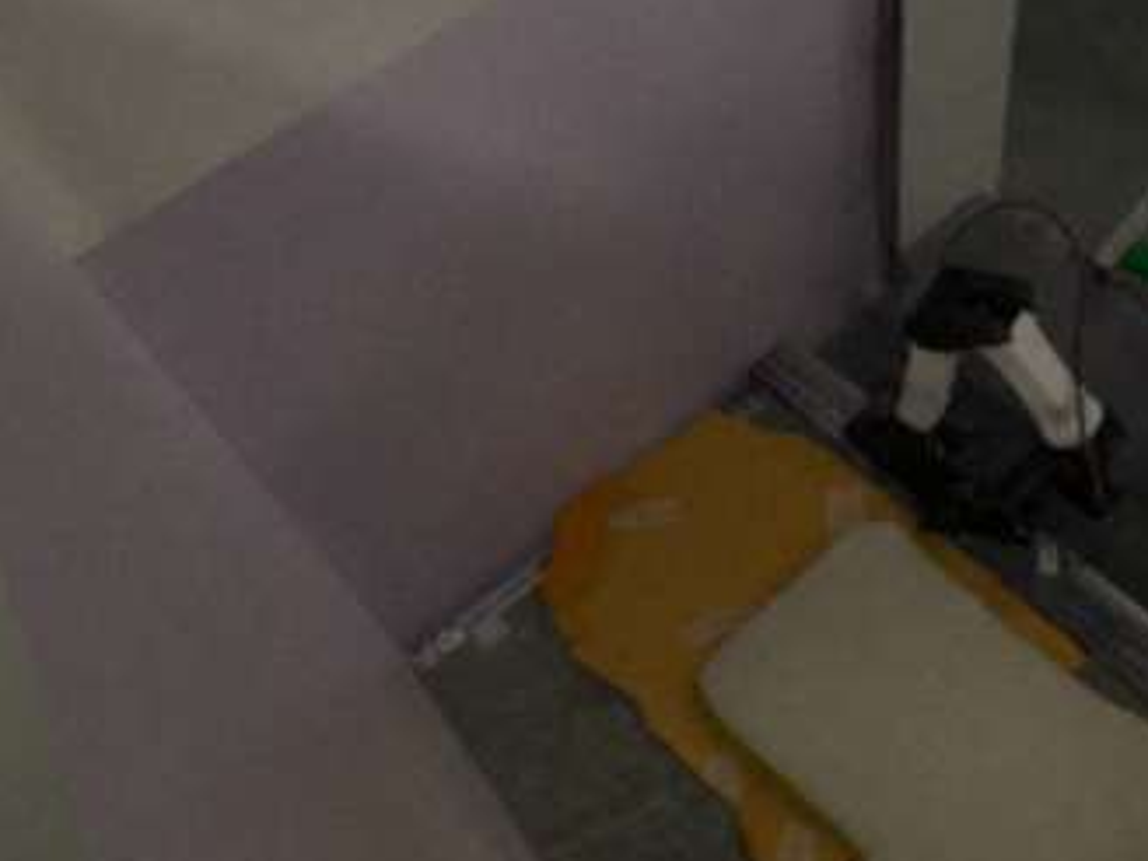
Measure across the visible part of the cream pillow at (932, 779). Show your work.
Physical size ≈ 34.5 cm
Edges: (854, 858), (1053, 660)
Size in the image = √((1053 − 854)² + (858 − 660)²) = 281 px
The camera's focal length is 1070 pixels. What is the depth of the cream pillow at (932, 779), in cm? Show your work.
Distance = focal length × physical size ÷ size in the image = 1070 × 34.5 ÷ 281 = 131.4 cm
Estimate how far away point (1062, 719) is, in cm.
126.3
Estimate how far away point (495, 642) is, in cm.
159.3
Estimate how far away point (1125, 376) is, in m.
1.616
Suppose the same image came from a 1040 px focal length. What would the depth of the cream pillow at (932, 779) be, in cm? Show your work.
Distance = focal length × physical size ÷ size in the image = 1040 × 34.5 ÷ 281 = 127.7 cm
